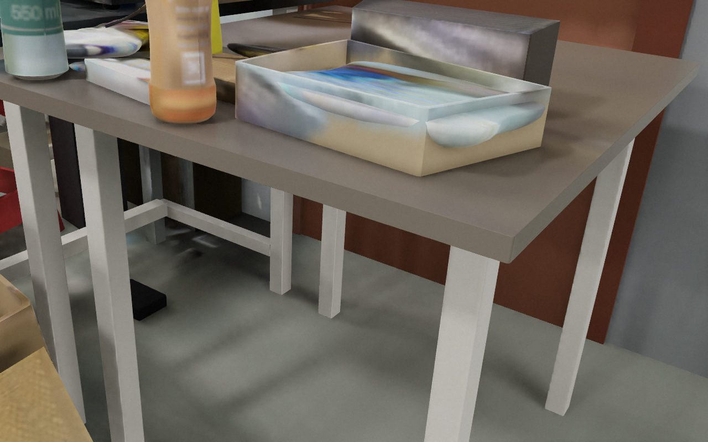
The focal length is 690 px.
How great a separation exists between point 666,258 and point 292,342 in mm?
844

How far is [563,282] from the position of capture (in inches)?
64.44

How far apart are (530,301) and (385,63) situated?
1.106 m

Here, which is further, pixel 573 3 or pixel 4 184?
pixel 4 184

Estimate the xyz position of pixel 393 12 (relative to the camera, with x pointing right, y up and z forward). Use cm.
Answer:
(4.5, 23.8, 78.2)

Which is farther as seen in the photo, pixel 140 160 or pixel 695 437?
pixel 140 160

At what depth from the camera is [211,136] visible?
0.647 metres

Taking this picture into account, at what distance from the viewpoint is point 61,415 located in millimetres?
707

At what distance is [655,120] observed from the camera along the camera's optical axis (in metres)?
1.395

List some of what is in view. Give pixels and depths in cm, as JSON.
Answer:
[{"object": "white box", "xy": [119, 73], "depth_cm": 74.6}, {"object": "orange drink bottle", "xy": [187, 76], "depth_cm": 65.2}]

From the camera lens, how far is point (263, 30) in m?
1.161

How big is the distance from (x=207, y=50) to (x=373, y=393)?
0.933 meters

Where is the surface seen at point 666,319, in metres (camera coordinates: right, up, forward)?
(0.701, -0.221, 1.535)

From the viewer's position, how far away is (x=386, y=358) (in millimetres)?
1524

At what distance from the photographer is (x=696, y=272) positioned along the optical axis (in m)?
1.466

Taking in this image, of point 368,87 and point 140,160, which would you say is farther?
point 140,160

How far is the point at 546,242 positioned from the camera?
1.627m

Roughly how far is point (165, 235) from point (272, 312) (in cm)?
52.1
